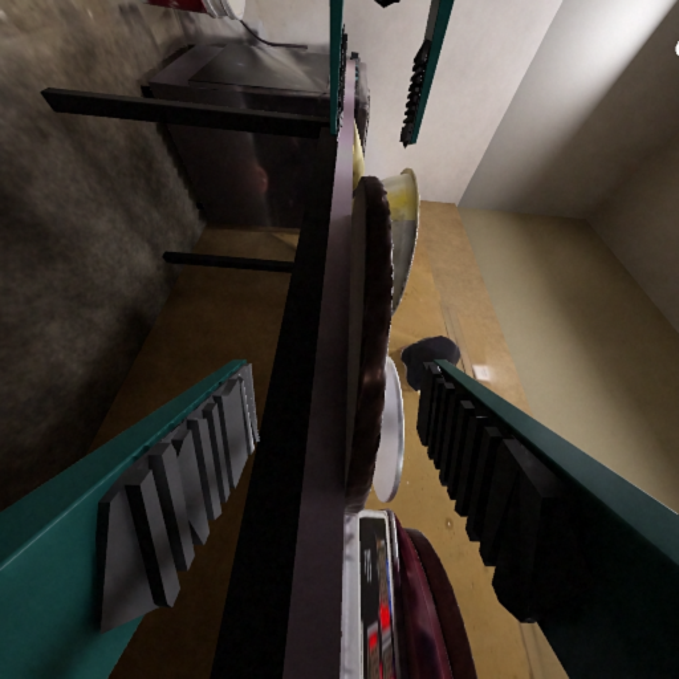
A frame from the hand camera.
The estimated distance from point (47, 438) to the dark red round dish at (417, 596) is 1019 mm.
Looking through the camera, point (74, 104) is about 614 mm away.
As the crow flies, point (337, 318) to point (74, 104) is 1035 mm.
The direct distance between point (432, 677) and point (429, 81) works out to 492 mm.
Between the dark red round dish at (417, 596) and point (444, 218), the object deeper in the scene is point (444, 218).
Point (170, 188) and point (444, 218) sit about 1632 mm from each other.
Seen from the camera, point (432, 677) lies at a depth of 222 mm.
